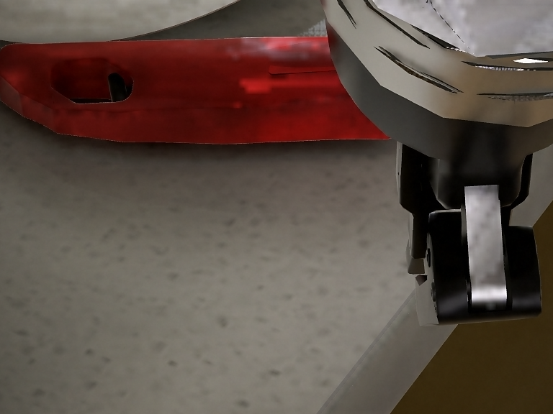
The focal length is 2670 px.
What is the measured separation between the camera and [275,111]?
890mm

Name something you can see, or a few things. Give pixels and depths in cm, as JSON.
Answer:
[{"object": "red long lighter", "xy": [231, 75], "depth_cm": 89.6}]

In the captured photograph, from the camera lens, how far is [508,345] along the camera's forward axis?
1.065 metres

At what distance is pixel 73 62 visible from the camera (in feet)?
3.021

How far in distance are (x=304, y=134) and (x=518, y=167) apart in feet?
0.794

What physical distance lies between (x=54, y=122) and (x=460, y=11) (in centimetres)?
38.8

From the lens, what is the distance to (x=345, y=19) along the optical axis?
58.9cm

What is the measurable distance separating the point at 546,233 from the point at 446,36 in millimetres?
559

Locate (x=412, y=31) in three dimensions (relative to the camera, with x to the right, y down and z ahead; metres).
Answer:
(0.029, -0.037, 0.564)

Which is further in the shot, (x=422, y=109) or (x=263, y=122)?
(x=263, y=122)

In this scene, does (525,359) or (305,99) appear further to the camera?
(525,359)

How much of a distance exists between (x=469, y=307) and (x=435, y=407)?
1.221ft

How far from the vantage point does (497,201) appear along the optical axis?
673 millimetres

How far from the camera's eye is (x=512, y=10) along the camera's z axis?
1.770ft

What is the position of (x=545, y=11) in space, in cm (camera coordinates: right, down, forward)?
(5.4, -4.0, 54.0)

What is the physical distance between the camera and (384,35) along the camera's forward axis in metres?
0.575

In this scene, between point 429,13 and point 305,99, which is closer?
point 429,13

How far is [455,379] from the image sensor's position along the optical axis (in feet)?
3.460
